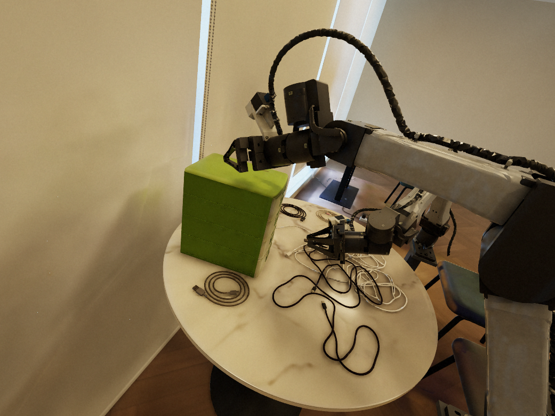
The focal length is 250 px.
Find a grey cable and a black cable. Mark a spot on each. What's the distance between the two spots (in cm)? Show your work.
Grey cable: at (202, 292), depth ≈ 57.5 cm
Black cable: at (312, 291), depth ≈ 65.2 cm
Difference in the image plane ≈ 27.0 cm
Depth difference = 65.2 - 57.5 = 7.7 cm
Total distance = √(difference in the image plane² + depth difference²) = √(27.0² + 7.7²) = 28.1 cm
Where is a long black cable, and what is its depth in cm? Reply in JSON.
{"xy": [375, 359], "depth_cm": 52.5}
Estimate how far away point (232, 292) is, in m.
0.59
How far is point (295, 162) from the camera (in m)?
0.44
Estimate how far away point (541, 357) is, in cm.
27.1
